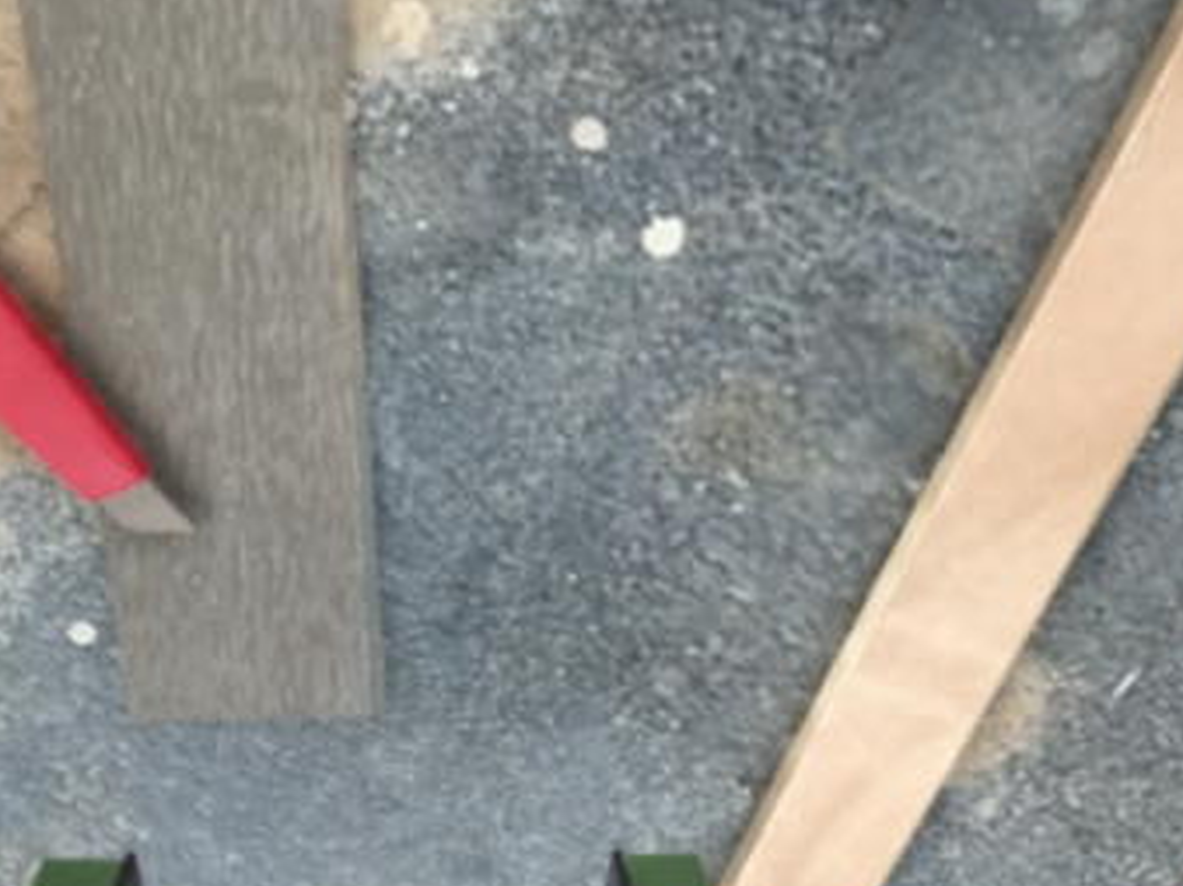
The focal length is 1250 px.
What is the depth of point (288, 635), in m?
0.311
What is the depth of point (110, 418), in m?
0.283
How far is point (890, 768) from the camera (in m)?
0.317
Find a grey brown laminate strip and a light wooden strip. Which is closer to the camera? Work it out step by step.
Grey brown laminate strip: pixel (232, 43), depth ≈ 25.8 cm
Light wooden strip: pixel (929, 621), depth ≈ 30.1 cm
Compare the depths: 25.8 < 30.1
Answer: grey brown laminate strip
